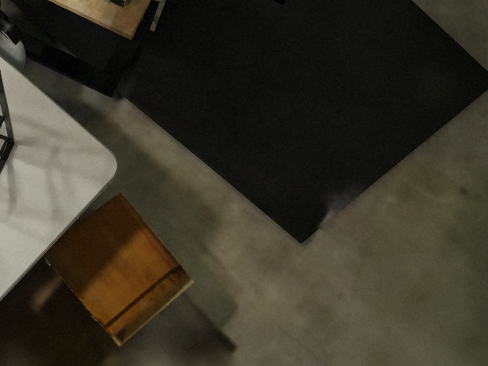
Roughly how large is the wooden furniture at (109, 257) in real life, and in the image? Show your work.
Actual size ≈ 34.2 cm
Endpoints: (79, 221), (156, 314)
Size in pixels = sqrt((156 - 79)^2 + (314 - 221)^2) = 121 px
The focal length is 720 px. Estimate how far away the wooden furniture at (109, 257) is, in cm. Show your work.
Distance from the camera = focal length * actual size / size in pixels = 720 * 34.2 / 121 = 203.5 cm
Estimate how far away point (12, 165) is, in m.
1.66
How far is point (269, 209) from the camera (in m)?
2.74
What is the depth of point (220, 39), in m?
2.81
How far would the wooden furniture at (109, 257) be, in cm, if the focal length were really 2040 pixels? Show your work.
Distance from the camera = focal length * actual size / size in pixels = 2040 * 34.2 / 121 = 576.6 cm
